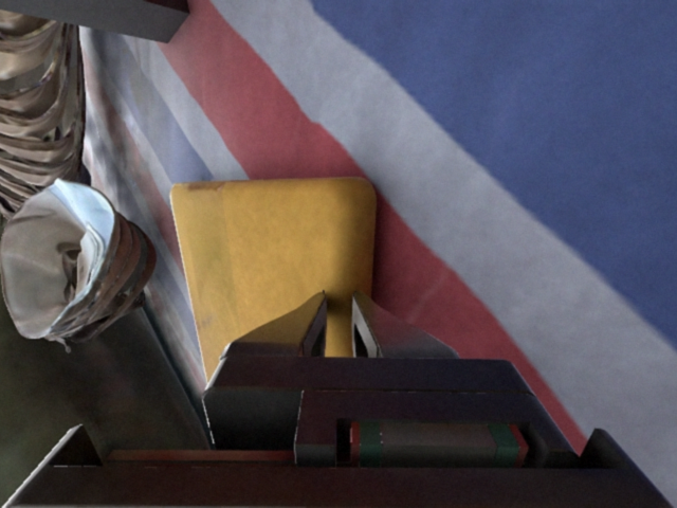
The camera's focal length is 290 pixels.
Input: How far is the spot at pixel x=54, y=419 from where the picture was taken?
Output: 35.6 centimeters
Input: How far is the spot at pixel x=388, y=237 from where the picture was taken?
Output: 14.2 centimeters
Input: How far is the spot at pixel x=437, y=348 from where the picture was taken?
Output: 7.2 centimeters
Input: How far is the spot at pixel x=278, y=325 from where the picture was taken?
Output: 8.8 centimeters
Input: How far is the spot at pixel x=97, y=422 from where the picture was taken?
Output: 37.5 centimeters
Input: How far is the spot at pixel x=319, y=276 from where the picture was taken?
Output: 14.5 centimeters
